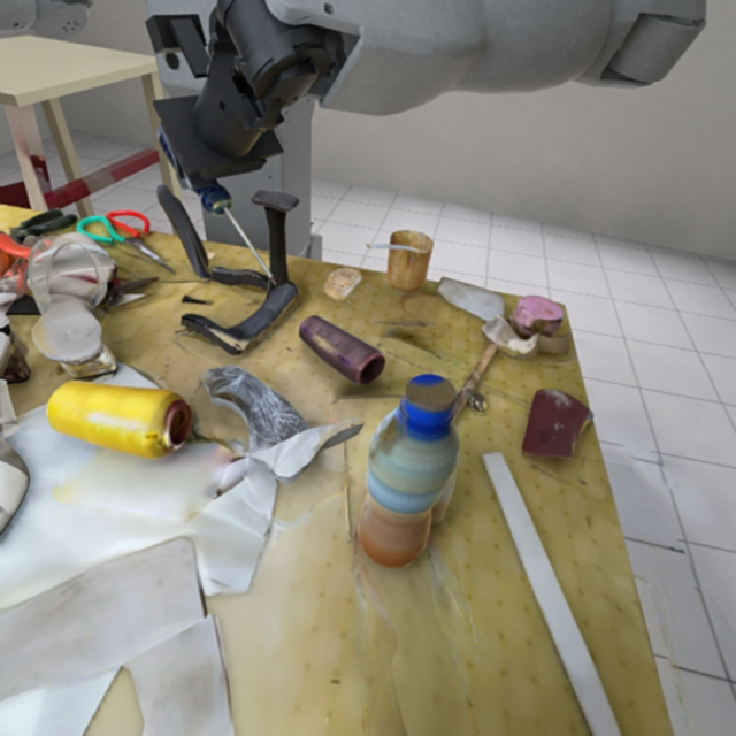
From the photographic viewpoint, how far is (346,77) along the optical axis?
0.35 m

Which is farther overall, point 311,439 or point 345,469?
point 345,469

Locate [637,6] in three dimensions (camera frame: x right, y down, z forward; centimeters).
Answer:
(25.5, -34.2, 43.4)

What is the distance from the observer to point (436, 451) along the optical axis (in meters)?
0.30

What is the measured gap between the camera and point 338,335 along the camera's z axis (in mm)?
559

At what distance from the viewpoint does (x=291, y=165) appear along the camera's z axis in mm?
872

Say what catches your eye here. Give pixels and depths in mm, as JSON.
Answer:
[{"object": "water bottle", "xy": [385, 535], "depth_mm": 370}, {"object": "dark red sandpaper", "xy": [545, 431], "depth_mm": 515}, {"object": "yellow thread cone", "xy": [136, 427], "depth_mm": 417}, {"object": "blue black screwdriver", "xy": [211, 194], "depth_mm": 484}, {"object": "white strip", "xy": [560, 630], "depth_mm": 370}]

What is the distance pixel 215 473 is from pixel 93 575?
0.13m

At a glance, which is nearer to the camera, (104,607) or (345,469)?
(104,607)

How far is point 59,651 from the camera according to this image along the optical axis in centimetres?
33.0

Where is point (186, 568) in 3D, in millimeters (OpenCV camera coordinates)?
(-150, 167, 381)

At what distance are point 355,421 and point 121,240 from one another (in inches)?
22.24

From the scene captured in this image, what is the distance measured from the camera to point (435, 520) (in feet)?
1.41

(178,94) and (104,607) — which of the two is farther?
(178,94)

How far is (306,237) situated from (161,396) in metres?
0.70

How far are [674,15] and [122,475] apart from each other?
0.70 m

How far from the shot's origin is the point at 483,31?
364mm

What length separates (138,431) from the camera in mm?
416
